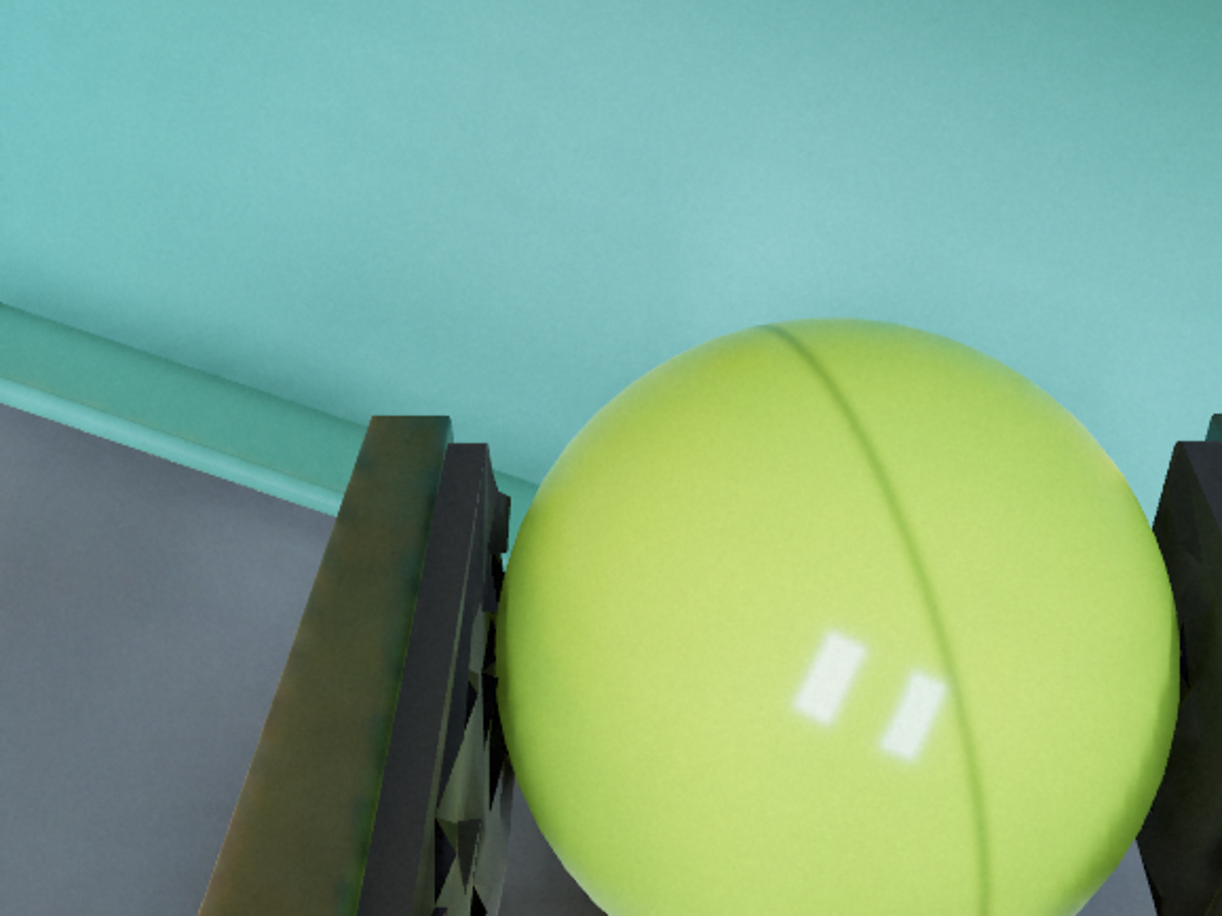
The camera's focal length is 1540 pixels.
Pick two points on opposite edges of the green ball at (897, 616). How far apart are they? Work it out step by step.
Real span ≈ 3.1 cm
Opposite edges: (496, 616), (1177, 616)
Span in pixels = 1177 - 496 = 681 px
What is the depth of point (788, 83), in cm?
17.5
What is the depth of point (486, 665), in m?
0.08
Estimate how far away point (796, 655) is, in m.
0.06
